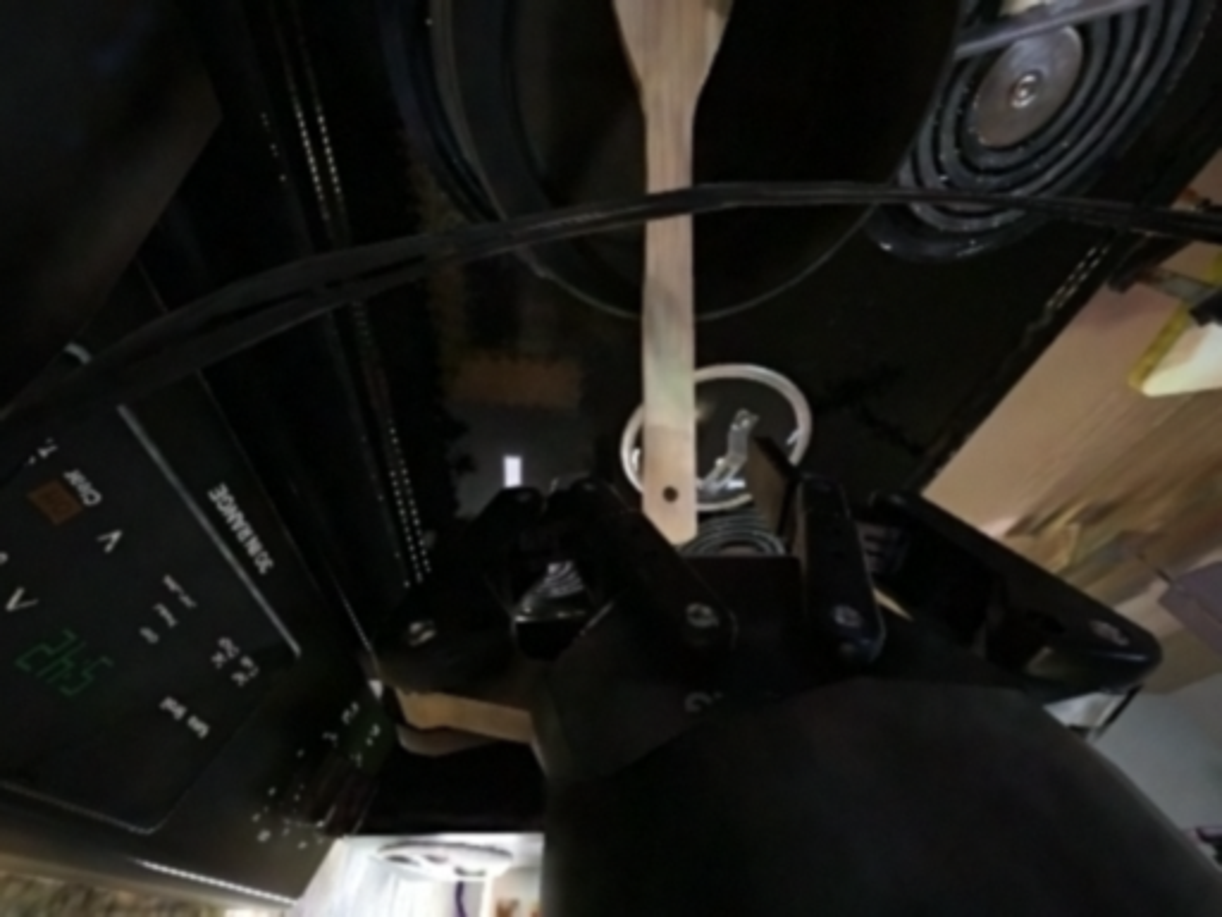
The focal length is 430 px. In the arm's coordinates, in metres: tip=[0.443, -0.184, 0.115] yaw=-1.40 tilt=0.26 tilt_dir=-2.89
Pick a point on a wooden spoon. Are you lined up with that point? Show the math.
Wooden spoon: pixel (664, 414)
Where the gripper would land: (664, 402)
Offset right in the image ≈ 0.000 m
Offset up in the image ≈ -0.005 m
Image right, in the arm's axes = (cos(yaw), sin(yaw)) = (cos(-1.40), sin(-1.40)) = (0.170, -0.985)
Image up, in the arm's axes = (-sin(yaw), cos(yaw)) = (0.985, 0.170)
Move = offset right · image right + offset up · image up = 0.000 · (0.170, -0.985) + (-0.005) · (0.985, 0.170) = (-0.005, -0.001) m
New position = tip + move = (0.443, -0.184) + (-0.005, -0.001) = (0.438, -0.185) m
Distance to move = √((-0.005)² + (-0.001)²) = 0.005 m
Lined up (within 0.02 m)? 0.005 < 0.02, so yes
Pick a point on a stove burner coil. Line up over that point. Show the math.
Stove burner coil: pixel (1010, 91)
Where the gripper would land: (664, 402)
Offset right in the image ≈ 0.202 m
Offset up in the image ≈ 0.113 m
Image right, in the arm's axes = (cos(yaw), sin(yaw)) = (cos(-1.40), sin(-1.40)) = (0.170, -0.985)
Image up, in the arm's axes = (-sin(yaw), cos(yaw)) = (0.985, 0.170)
Move = offset right · image right + offset up · image up = 0.202 · (0.170, -0.985) + 0.113 · (0.985, 0.170) = (0.146, -0.180) m
New position = tip + move = (0.443, -0.184) + (0.146, -0.180) = (0.589, -0.364) m
Distance to move = √(0.146² + (-0.180)²) = 0.232 m
Lined up to begin with (within 0.02 m)? 0.232 ≥ 0.02, so no
